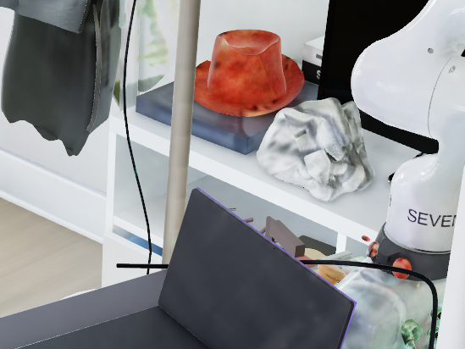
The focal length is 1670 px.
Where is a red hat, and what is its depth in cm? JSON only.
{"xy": [242, 88], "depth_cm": 320.7}
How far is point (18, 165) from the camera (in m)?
4.13
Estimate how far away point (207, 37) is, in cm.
364.6
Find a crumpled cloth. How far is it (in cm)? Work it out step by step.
Location: (338, 163)
Opposite edges: (260, 165), (363, 139)
Size in the image = √((363 - 260)² + (165 - 139)²) = 106 px
Actual size ≈ 19.3 cm
Distance = focal length × actual size / size in the image = 1670 × 19.3 / 106 = 304.1 cm
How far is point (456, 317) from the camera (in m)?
1.81
